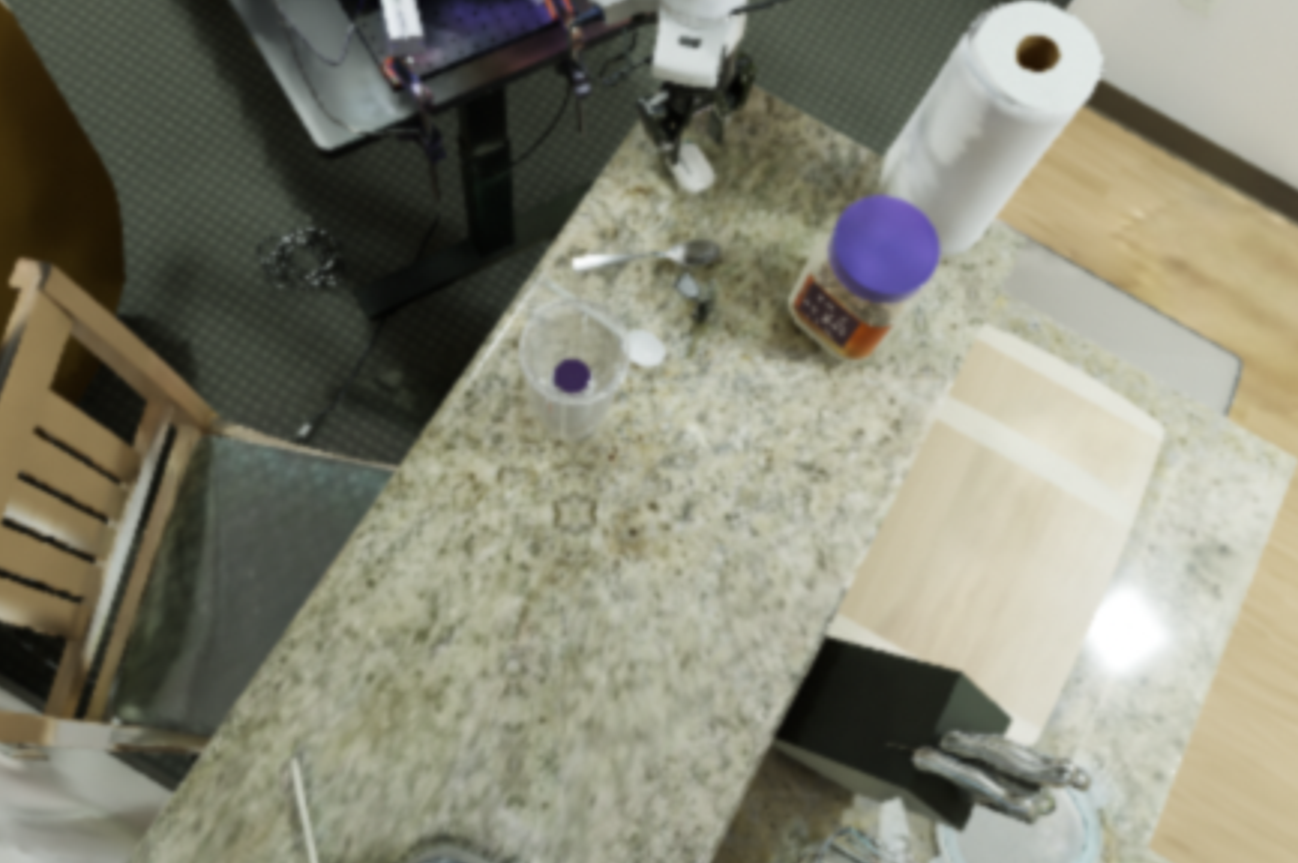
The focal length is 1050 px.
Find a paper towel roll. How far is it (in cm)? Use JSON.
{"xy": [975, 133], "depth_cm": 107.3}
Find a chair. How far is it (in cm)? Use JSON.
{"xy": [193, 615], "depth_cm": 139.7}
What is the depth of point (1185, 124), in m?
2.467
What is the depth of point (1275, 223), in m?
2.541
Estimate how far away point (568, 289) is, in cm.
121.6
